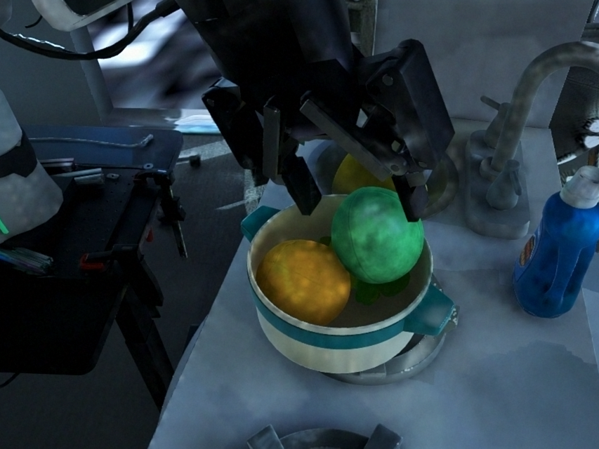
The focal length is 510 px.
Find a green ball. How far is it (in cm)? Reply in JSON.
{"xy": [380, 222], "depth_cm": 31.8}
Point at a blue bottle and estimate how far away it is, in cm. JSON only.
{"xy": [575, 236], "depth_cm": 34.7}
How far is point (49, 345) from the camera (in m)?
0.76
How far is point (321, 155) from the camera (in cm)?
56.2
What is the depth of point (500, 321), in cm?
40.7
